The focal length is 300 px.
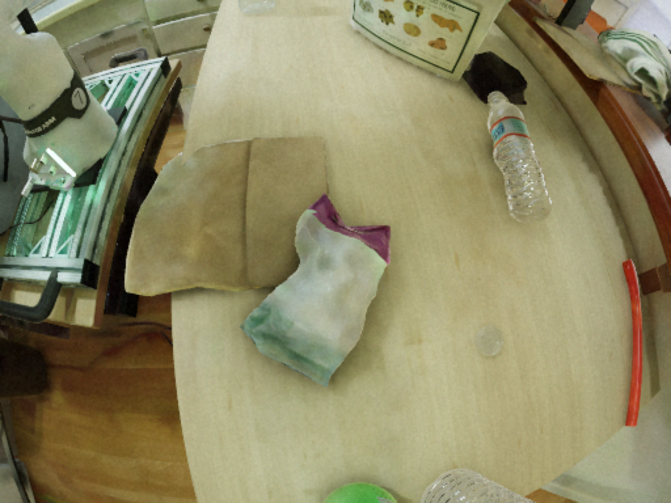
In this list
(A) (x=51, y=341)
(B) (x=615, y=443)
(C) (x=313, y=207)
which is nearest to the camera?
(C) (x=313, y=207)

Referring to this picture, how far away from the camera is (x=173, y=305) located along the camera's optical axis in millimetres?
246

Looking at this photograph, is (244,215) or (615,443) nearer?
(244,215)

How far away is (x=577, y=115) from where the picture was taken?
0.414 metres

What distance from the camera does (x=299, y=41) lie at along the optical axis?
399 mm

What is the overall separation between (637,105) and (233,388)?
0.654 meters

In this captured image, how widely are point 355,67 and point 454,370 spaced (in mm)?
406

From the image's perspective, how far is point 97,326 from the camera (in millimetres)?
344

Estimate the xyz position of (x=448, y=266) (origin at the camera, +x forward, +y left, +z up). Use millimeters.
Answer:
(283, -112, -15)

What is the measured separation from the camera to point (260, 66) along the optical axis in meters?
0.368

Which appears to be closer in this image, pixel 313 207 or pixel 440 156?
pixel 313 207

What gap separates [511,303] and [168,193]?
37.8 centimetres

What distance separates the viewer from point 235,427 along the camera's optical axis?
21.5 centimetres

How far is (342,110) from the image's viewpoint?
34.4 centimetres

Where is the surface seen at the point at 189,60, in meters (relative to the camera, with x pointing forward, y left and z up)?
(1.011, 0.628, 0.819)

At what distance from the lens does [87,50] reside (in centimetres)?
75.3

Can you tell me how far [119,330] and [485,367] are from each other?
1323 mm
